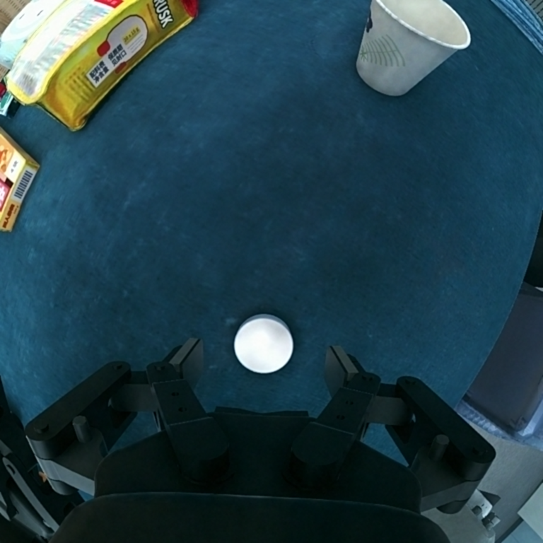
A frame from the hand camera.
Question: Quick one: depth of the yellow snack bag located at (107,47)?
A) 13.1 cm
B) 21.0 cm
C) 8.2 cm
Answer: A) 13.1 cm

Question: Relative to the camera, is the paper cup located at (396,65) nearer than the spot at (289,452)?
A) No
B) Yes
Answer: A) No

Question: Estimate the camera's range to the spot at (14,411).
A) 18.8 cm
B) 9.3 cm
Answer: A) 18.8 cm

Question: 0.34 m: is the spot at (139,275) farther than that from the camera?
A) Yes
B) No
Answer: B) No

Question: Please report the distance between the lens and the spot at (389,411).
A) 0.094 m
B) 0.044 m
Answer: A) 0.094 m

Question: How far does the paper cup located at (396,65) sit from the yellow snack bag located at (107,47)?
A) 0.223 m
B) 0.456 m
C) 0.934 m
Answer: A) 0.223 m

